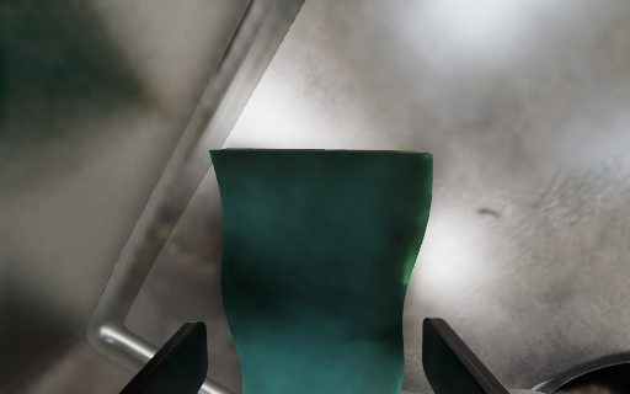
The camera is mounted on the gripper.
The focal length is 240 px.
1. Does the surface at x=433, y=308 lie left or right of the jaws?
right
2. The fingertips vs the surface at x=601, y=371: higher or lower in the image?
higher
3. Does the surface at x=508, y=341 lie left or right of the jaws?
right
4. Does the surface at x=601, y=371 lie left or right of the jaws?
right
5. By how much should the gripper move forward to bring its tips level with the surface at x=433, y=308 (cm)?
approximately 0.8 cm
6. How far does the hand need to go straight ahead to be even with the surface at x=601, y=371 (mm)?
approximately 61 mm
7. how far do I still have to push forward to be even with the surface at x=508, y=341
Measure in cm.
approximately 1.1 cm
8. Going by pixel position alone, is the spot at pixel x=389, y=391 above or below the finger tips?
below
